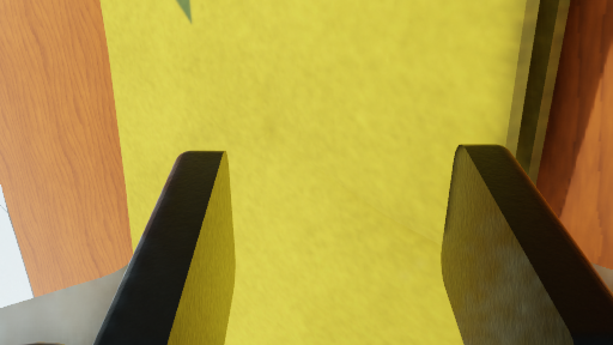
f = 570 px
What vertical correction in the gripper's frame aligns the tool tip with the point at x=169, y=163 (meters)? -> It's 0.05 meters down in the gripper's frame.
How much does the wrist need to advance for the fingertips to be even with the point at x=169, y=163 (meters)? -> Looks like 0.12 meters.
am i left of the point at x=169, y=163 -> No
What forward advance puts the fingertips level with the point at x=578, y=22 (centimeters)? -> Looks like 4 centimeters.
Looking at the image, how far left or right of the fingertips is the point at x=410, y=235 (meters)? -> Probably 0.02 meters to the right.
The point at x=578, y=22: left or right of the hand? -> Right.
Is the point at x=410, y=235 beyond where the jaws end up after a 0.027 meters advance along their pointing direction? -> Yes
